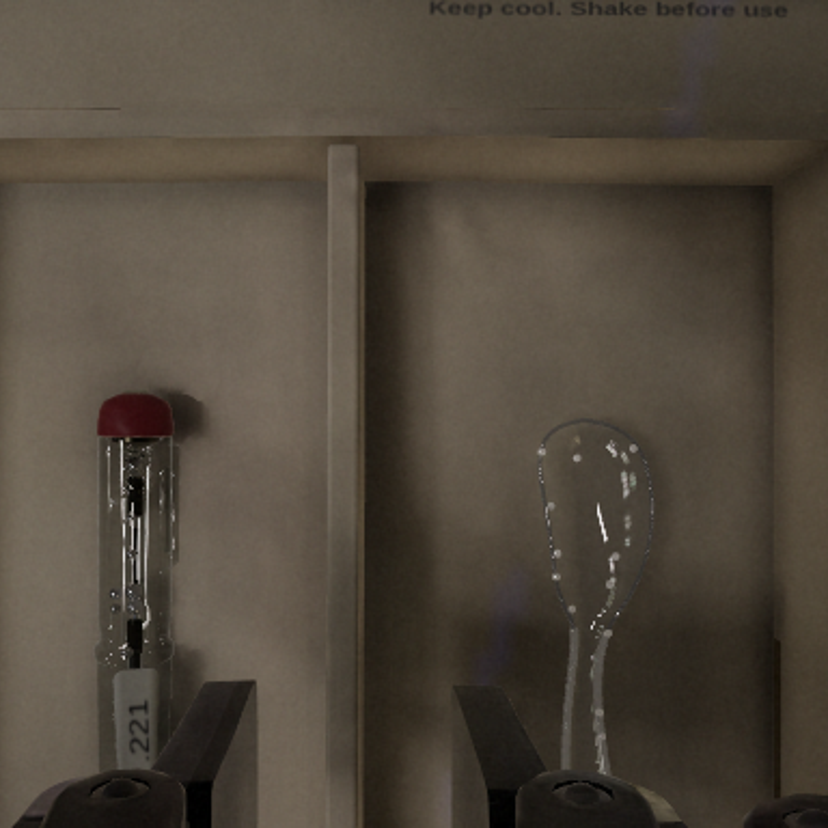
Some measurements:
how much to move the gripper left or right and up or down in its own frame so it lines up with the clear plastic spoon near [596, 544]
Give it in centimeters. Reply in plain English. Aligning the claw with the clear plastic spoon near [596, 544] in gripper coordinates takes 4.9 cm right and 2.2 cm up.
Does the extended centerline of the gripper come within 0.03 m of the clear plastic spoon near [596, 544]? no
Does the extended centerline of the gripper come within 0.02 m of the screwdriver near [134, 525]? no
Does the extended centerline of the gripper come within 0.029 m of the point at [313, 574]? yes
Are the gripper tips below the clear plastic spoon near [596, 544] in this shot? Yes.
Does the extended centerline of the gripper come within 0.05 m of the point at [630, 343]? no
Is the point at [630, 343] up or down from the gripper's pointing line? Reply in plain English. In gripper coordinates, the vertical direction toward the point at [630, 343] is up.
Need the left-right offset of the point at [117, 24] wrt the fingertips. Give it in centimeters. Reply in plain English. The side offset from the fingertips to the point at [117, 24] works out to 4.2 cm left.
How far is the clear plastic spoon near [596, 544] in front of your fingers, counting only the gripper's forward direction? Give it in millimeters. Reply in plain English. Measured along the approach axis, the fingertips are short of the clear plastic spoon near [596, 544] by 59 mm.
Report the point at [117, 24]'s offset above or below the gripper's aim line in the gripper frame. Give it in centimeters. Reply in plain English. The up/down offset of the point at [117, 24] from the tool axis, in gripper coordinates, is 11.7 cm up.
